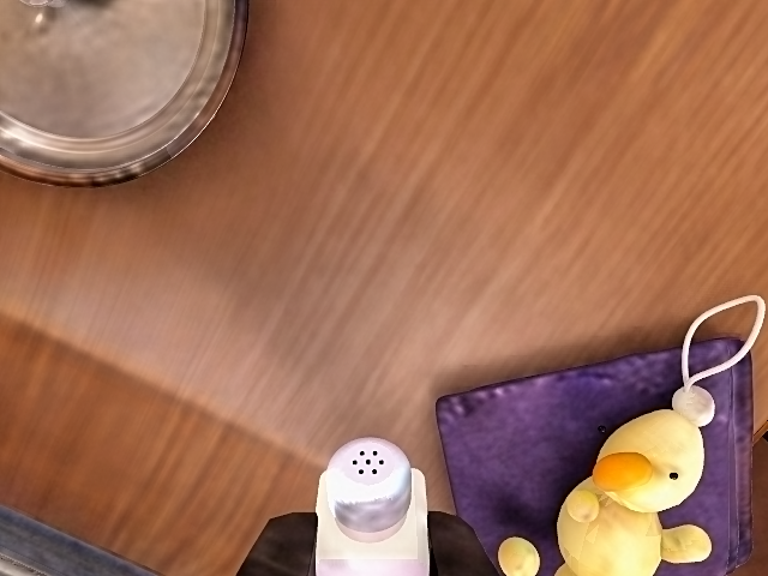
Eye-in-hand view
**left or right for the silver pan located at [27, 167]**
left

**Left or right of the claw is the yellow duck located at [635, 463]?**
right

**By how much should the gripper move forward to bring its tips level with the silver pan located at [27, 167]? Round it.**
about 3 cm

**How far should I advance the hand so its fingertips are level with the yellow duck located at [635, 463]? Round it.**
about 2 cm

